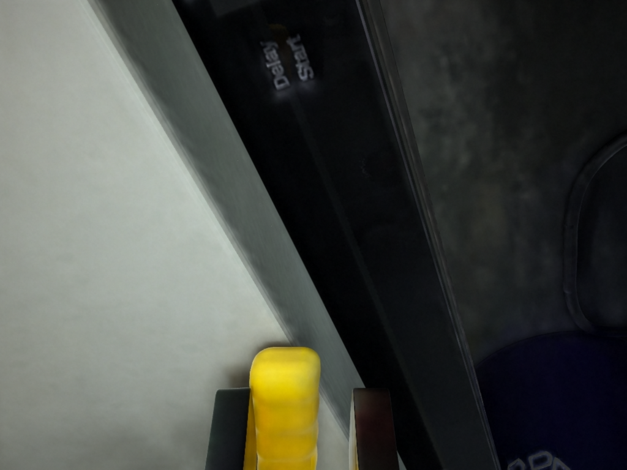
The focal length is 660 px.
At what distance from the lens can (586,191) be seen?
124.5 centimetres

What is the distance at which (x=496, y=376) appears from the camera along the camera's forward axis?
153.5 cm

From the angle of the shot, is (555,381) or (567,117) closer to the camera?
(567,117)

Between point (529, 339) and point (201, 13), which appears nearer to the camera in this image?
point (201, 13)

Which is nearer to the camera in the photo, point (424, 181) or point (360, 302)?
point (360, 302)

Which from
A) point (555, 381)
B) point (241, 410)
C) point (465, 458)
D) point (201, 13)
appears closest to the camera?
point (241, 410)

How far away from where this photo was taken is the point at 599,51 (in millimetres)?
1046

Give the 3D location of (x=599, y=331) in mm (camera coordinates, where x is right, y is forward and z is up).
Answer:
(651, 1508, -220)

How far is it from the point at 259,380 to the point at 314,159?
0.238 feet

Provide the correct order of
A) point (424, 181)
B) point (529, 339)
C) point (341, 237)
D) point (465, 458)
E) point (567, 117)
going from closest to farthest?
point (341, 237)
point (465, 458)
point (424, 181)
point (567, 117)
point (529, 339)

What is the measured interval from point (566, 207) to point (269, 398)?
125.6cm

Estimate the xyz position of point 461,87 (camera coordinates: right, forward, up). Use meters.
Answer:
(0.243, 1.086, 0.243)

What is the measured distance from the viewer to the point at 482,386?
156.0cm

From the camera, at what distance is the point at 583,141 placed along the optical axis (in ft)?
3.823

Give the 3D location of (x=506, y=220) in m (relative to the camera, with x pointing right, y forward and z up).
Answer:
(0.376, 1.291, 0.029)

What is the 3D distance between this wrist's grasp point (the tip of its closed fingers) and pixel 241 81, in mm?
80

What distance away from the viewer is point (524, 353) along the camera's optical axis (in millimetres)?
1521

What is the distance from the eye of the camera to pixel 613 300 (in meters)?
1.462

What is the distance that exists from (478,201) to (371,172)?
112.0cm

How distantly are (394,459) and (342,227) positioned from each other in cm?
9.3

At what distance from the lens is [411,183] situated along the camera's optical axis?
0.181m

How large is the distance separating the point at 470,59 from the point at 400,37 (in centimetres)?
12.2

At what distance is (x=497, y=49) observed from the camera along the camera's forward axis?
104.0 cm

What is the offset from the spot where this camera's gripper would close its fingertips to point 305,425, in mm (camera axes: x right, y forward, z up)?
(0, 3, -1)

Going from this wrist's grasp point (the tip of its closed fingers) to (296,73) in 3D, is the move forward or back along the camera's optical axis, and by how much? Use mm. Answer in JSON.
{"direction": "forward", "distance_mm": 32}

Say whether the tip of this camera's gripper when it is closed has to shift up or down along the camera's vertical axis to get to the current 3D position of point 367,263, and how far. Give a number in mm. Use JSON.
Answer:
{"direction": "up", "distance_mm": 27}

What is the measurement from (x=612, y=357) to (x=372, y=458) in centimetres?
154.1
